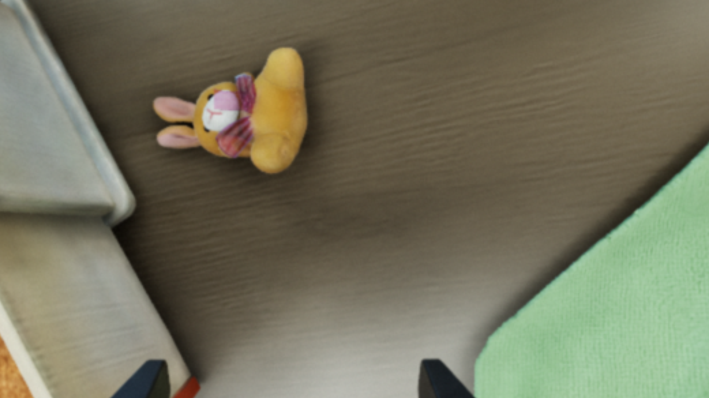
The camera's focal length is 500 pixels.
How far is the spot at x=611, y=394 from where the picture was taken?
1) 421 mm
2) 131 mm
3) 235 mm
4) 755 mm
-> 3) 235 mm
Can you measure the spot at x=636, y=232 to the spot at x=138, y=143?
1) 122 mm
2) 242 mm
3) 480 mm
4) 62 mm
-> 2) 242 mm
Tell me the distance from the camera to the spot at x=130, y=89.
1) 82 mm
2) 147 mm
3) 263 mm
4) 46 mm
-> 3) 263 mm
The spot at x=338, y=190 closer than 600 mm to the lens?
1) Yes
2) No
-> 1) Yes
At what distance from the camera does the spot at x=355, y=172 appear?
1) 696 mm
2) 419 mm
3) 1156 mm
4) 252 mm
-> 4) 252 mm
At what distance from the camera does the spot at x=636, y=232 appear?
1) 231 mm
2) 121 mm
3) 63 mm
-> 1) 231 mm
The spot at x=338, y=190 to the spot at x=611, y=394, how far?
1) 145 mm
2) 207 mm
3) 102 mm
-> 1) 145 mm
